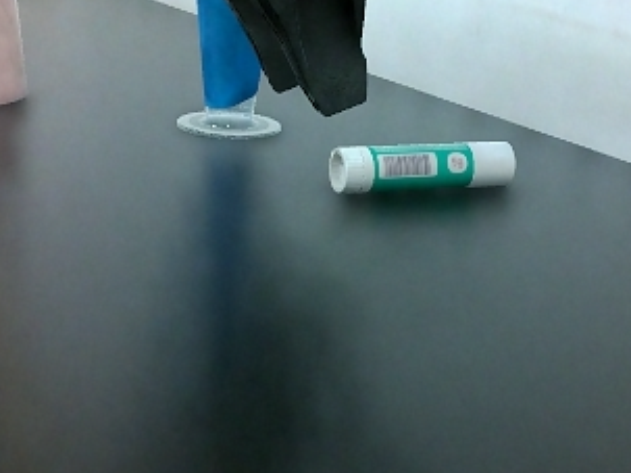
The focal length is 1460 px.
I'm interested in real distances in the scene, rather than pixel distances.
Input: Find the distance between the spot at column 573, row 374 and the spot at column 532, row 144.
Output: 29.5 cm
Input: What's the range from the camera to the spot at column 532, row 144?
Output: 72.2 cm
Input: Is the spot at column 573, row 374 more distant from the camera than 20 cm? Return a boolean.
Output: True
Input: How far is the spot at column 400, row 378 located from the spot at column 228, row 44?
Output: 30.0 cm
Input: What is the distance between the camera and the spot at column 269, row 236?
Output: 55.3 cm
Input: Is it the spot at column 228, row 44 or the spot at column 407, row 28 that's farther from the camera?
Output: The spot at column 407, row 28
